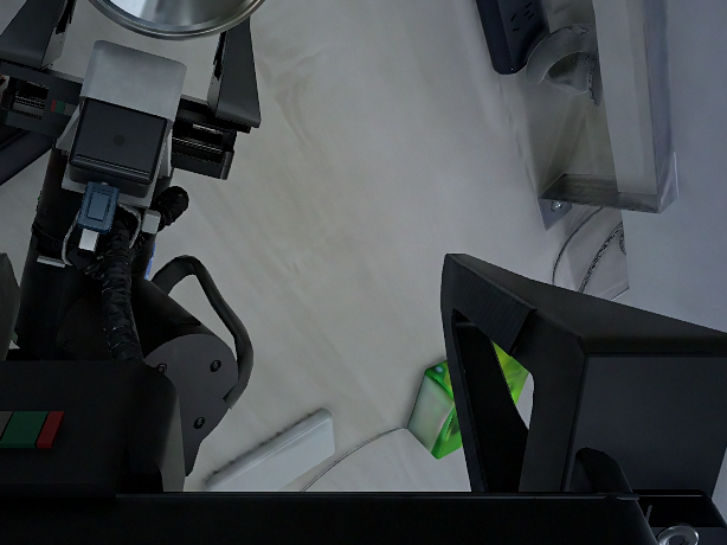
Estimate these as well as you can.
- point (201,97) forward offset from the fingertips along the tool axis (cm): 39.4
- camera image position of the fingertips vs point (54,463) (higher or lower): higher
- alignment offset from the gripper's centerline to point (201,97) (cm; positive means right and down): [-5.5, 8.8]
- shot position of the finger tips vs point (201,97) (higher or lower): lower
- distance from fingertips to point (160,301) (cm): 17.2
